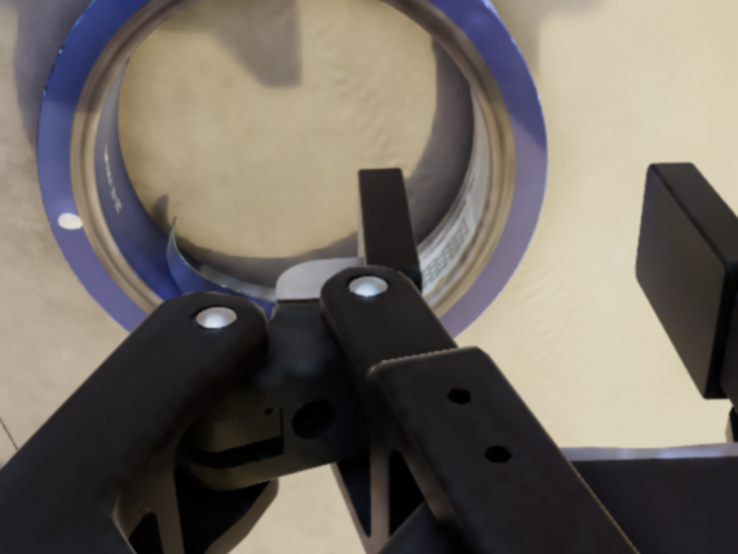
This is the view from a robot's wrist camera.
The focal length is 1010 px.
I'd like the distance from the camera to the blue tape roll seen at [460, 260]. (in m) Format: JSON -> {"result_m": 0.200}
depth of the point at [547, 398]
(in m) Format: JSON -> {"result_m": 0.246}
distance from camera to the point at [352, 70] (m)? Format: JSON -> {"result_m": 0.206}
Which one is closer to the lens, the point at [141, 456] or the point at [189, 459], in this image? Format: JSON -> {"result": "point at [141, 456]"}
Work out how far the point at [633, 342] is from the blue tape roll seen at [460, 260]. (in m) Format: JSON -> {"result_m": 0.062}
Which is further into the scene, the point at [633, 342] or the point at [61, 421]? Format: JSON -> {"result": "point at [633, 342]"}
